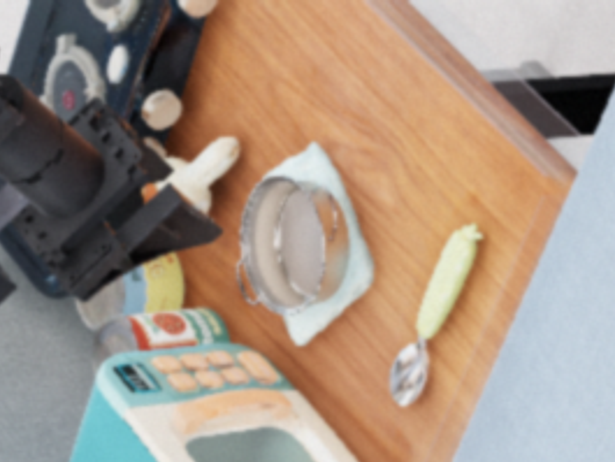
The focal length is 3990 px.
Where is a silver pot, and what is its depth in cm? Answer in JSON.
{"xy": [275, 219], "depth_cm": 286.4}
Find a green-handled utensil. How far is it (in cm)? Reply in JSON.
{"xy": [437, 296], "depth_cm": 271.3}
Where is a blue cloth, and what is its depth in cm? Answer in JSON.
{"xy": [298, 326], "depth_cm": 286.4}
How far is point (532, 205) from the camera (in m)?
2.643
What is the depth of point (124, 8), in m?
2.934
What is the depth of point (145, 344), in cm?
290.5
